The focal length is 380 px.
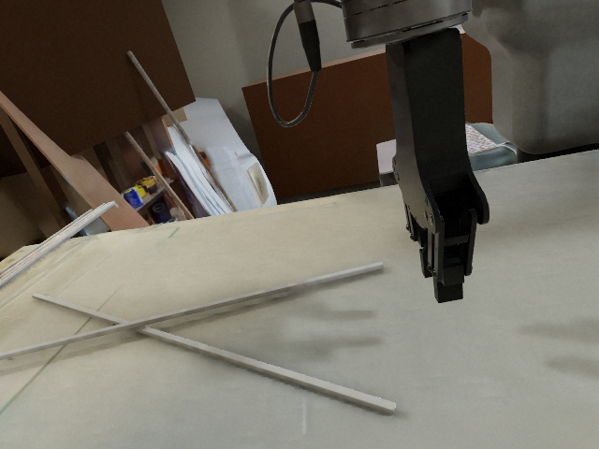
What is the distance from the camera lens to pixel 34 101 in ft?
3.99

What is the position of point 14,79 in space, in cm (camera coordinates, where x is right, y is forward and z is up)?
(-87.7, 116.2, 44.5)

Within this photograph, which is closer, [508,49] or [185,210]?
[508,49]

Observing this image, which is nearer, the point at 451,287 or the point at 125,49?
the point at 451,287

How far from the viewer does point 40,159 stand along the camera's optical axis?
1216 mm

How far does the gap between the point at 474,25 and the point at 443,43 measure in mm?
445

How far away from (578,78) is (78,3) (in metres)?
1.66

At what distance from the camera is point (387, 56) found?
0.20 m

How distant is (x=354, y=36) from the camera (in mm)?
173

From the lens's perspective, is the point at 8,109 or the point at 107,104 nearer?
the point at 8,109

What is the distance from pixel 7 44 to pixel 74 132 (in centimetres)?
30.9

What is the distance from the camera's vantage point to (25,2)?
1226 millimetres

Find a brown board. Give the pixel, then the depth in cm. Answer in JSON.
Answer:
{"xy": [89, 186], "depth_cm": 125.3}

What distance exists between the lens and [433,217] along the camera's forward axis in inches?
6.94

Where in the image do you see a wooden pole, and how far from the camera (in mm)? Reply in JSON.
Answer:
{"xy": [154, 172], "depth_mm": 1696}

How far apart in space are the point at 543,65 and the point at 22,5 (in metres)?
1.50

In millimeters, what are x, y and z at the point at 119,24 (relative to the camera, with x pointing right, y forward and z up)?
(-778, 1630, 863)

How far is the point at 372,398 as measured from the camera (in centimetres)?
21.9

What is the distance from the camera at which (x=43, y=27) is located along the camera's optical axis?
127.8 cm
